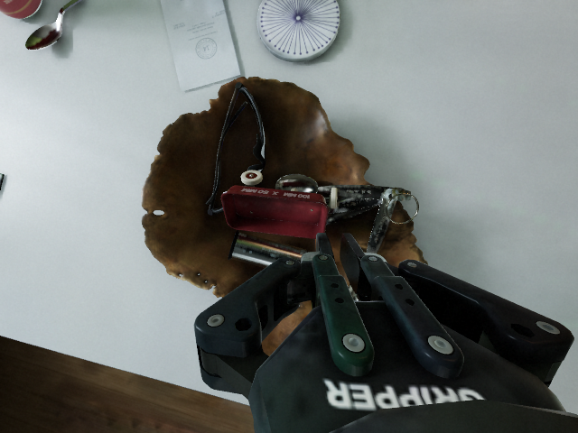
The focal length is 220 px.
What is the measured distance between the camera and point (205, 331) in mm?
74

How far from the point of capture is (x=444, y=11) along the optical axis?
0.892 feet

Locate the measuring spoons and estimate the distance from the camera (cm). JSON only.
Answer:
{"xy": [357, 204], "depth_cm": 22.8}

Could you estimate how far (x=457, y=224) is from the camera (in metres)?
0.26

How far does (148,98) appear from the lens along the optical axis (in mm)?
292

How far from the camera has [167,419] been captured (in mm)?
1014

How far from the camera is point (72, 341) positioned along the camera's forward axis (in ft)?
0.94

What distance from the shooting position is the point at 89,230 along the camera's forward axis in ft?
0.95

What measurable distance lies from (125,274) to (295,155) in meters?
0.27

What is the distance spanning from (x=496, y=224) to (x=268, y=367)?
0.32 meters

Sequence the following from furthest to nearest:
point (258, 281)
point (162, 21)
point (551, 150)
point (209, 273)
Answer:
point (162, 21)
point (551, 150)
point (209, 273)
point (258, 281)

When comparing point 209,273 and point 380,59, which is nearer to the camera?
point 209,273

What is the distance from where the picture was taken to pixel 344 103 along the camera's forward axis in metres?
0.28

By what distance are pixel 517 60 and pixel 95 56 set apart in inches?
21.08

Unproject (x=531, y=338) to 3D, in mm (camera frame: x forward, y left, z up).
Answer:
(71, -78, -40)

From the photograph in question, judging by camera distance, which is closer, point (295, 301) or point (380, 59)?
point (295, 301)

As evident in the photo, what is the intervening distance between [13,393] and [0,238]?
146.2 cm

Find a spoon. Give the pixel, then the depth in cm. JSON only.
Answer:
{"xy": [39, 41], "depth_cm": 29.7}

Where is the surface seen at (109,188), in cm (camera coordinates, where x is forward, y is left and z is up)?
(29.1, 23.5, 3.7)

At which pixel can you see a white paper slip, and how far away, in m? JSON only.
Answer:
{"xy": [206, 37], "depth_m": 0.287}
